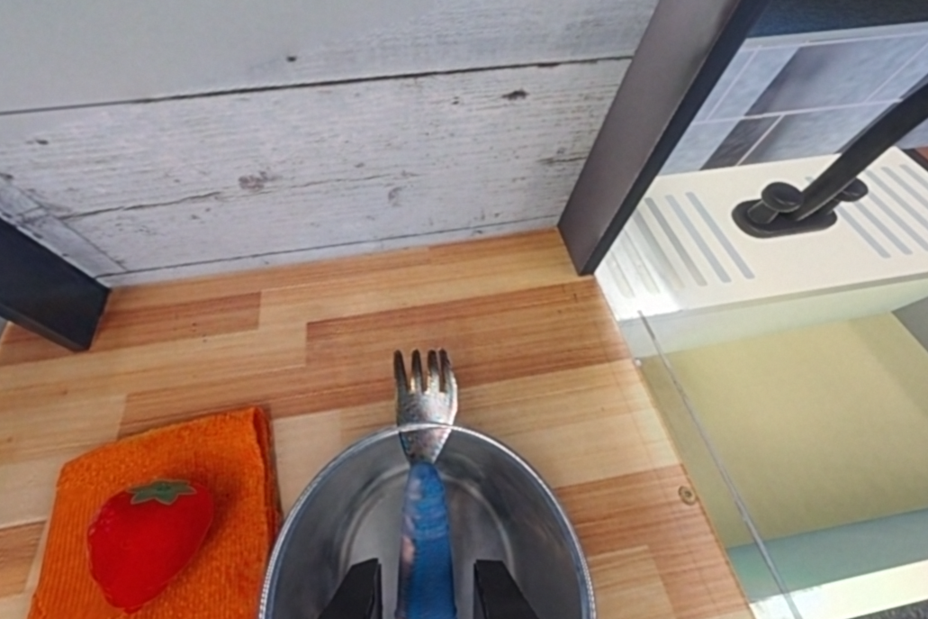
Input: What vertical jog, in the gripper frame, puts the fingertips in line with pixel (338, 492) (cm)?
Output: It's 2.3 centimetres up.
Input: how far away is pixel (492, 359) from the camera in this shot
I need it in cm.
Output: Somewhere near 21.3 centimetres.
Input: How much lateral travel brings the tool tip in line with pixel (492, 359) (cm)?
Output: 3.7 centimetres right.
